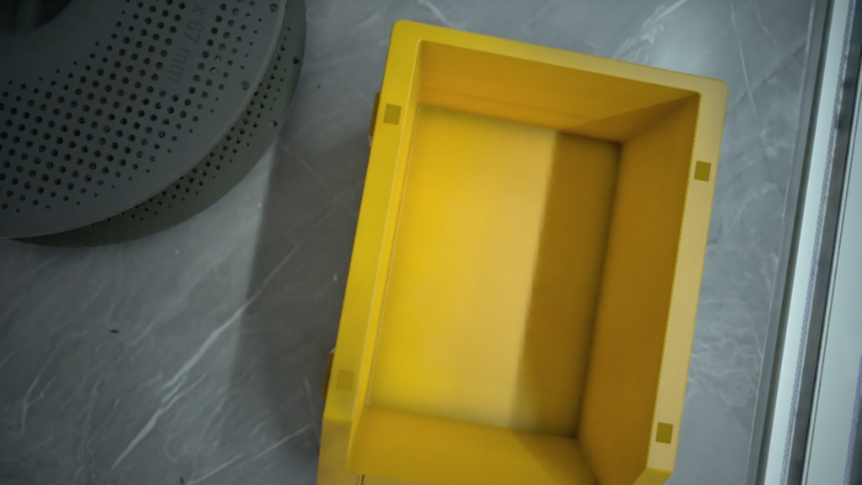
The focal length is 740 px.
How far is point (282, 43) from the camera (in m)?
0.328
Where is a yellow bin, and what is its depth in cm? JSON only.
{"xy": [550, 271], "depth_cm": 33.0}
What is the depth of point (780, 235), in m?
0.345
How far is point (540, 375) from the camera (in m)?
0.327
